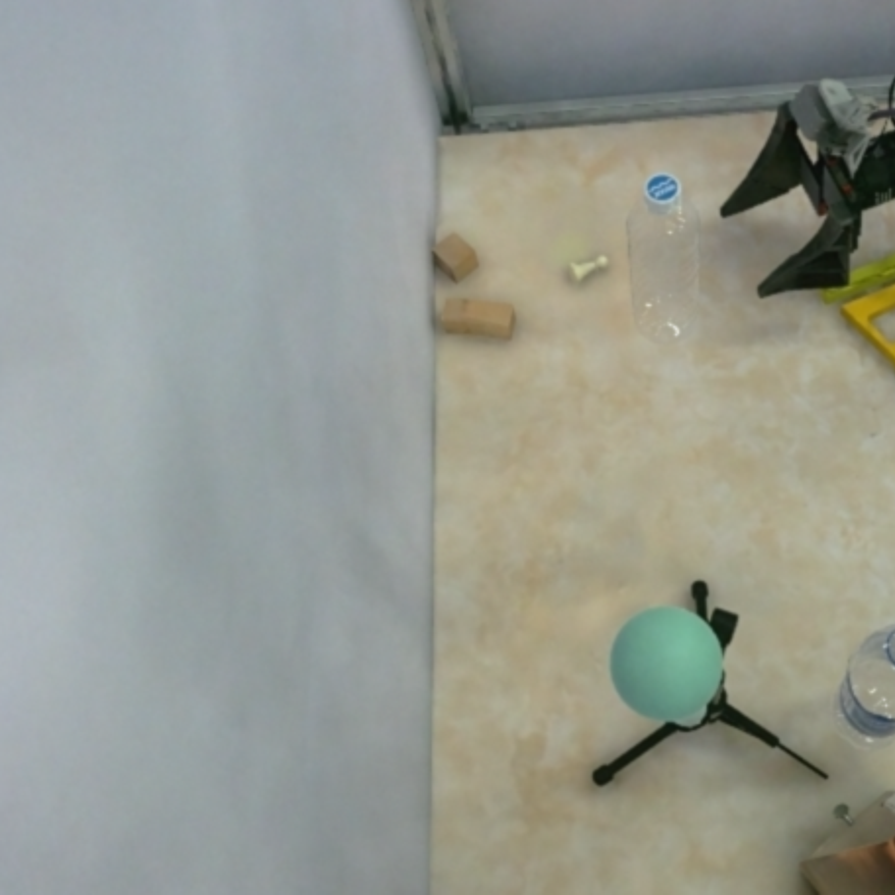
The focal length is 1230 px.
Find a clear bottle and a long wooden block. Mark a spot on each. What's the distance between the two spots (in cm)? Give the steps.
Clear bottle: at (656, 318), depth ≈ 112.2 cm
Long wooden block: at (456, 313), depth ≈ 116.9 cm
Difference across the image ≈ 18.9 cm
Depth difference = 116.9 - 112.2 = 4.7 cm
Straight-line distance = √(difference across the image² + depth difference²) = √(18.9² + 4.7²) = 19.5 cm
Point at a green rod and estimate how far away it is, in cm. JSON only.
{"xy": [685, 650], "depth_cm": 49.6}
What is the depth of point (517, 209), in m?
1.250
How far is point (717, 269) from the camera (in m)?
1.206
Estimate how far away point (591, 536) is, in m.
1.095
